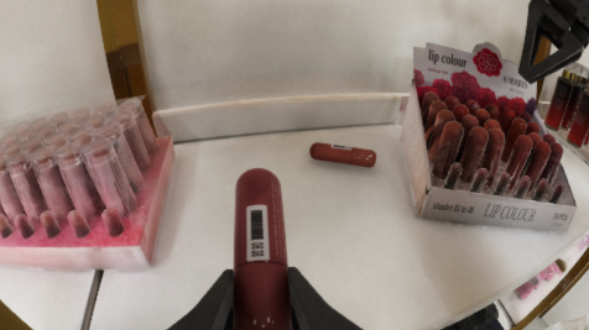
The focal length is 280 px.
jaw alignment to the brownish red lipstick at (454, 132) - Right by 19.0 cm and up by 2.8 cm.
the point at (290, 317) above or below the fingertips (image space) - Below.
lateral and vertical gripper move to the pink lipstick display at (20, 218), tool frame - Left by 20.8 cm and down by 2.7 cm.
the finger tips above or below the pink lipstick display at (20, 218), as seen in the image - Below.
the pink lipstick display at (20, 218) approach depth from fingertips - 7.4 cm.
